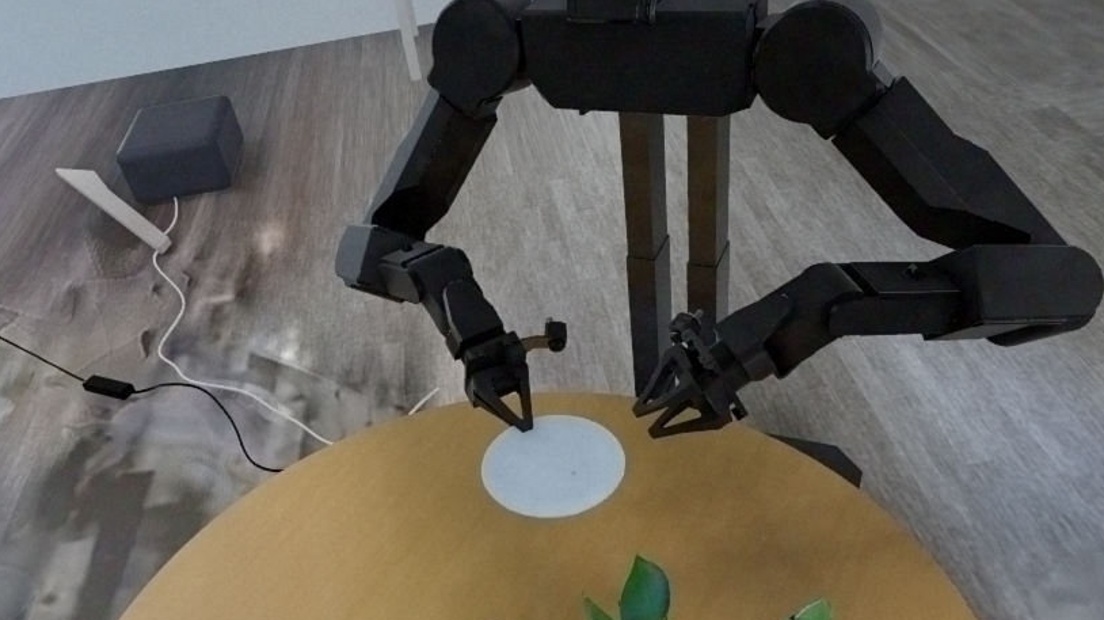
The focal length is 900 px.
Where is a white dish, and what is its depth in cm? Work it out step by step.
Pixel: (540, 471)
Edge pixels: (481, 466), (624, 466)
Span in the image = 624 - 481 = 143 px
Physical span ≈ 15.8 cm
Depth = focal length * physical span / span in the image = 900 * 15.8 / 143 = 99.4 cm
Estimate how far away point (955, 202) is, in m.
0.963
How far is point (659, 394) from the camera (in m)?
1.523
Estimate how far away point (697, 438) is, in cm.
122.0
